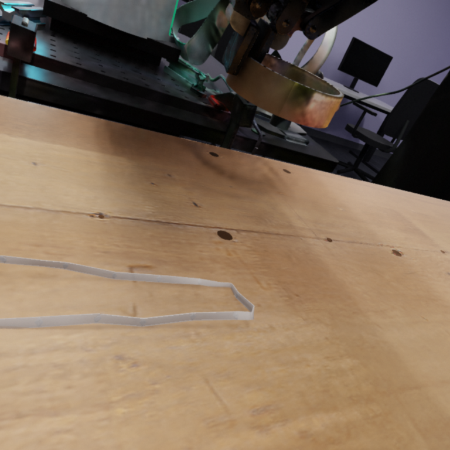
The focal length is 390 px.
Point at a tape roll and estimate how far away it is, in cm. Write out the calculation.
Pixel: (305, 100)
Edge pixels: (240, 68), (333, 114)
Size in the image = √((333 - 240)² + (114 - 68)²) = 104 px
True size ≈ 7.4 cm
Distance = focal length × true size / size in the image = 390 × 7.4 / 104 = 27.8 cm
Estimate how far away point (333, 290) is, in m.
0.226
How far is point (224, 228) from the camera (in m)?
0.236
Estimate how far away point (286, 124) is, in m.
0.599
